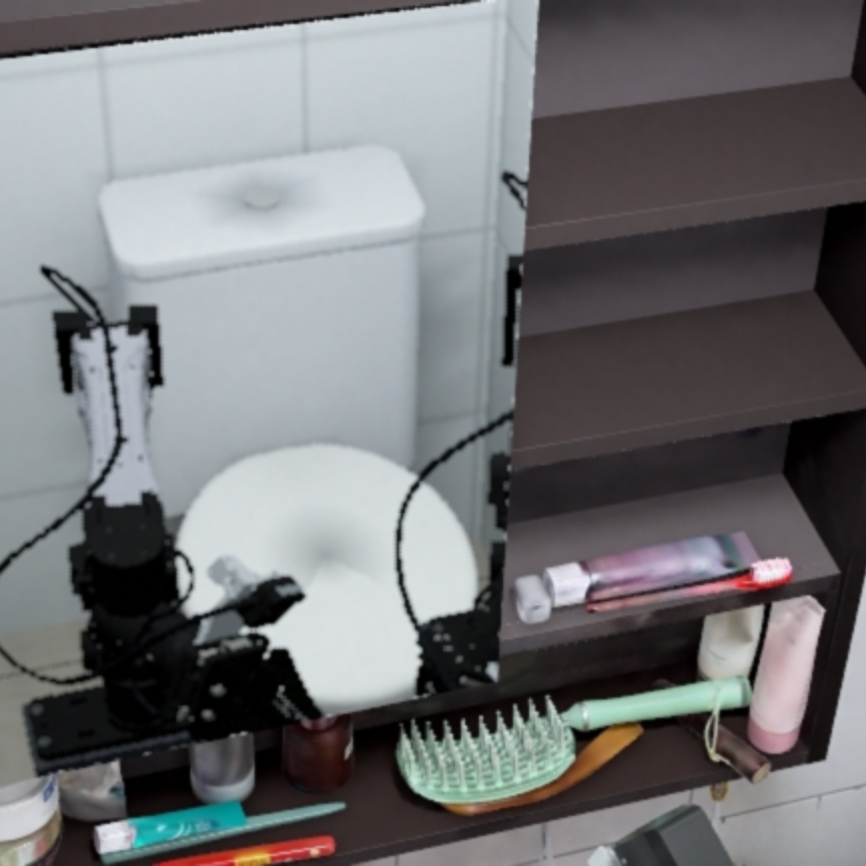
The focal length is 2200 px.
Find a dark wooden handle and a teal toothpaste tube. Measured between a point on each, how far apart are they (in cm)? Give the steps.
Dark wooden handle: pixel (730, 746), depth ~ 158.4 cm
Teal toothpaste tube: pixel (165, 830), depth ~ 149.4 cm
Offset in the image plane ~ 39.3 cm
Depth offset = 158.4 - 149.4 = 9.0 cm
Total distance = sqrt(offset in the image plane**2 + depth offset**2) = sqrt(39.3**2 + 9.0**2) = 40.3 cm
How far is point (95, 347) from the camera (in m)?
1.16
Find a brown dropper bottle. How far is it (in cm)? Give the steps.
Position in the image: (333, 764)
Edges: (282, 756), (352, 751)
Apparent size = sqrt((352 - 282)**2 + (756 - 751)**2) = 70 px
Actual size ~ 4.8 cm
Distance = focal length * actual size / apparent size = 2200 * 4.8 / 70 = 150.9 cm
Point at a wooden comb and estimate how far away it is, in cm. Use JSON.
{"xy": [600, 754], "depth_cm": 158.1}
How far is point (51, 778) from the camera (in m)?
1.44
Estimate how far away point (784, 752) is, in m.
1.61
